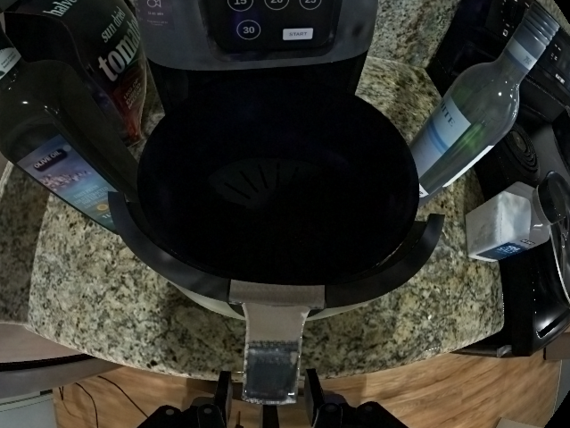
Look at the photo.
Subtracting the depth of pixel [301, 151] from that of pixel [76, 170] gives -15.1 cm.
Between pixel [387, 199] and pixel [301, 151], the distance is 13.0 cm.
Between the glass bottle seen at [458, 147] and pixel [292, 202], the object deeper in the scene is pixel [292, 202].
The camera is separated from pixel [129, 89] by 27.6 cm.
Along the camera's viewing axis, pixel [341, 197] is 29.7 cm out.
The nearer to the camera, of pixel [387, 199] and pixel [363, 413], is pixel [363, 413].
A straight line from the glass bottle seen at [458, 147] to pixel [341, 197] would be 15.2 cm long.
